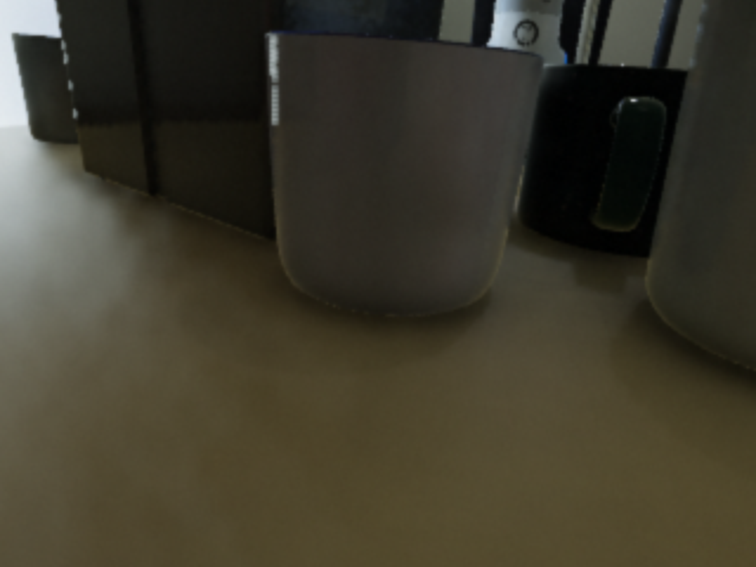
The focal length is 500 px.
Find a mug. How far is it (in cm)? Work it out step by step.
Position in the image: (412, 114)
Opposite edges: (384, 313), (405, 38)
Apparent size = sqrt((405 - 384)^2 + (313 - 38)^2) = 276 px
Actual size: about 8.2 cm
Distance = focal length * actual size / apparent size = 500 * 8.2 / 276 = 14.9 cm
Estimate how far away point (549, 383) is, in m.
0.13
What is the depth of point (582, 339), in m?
0.16
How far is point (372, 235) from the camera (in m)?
0.15
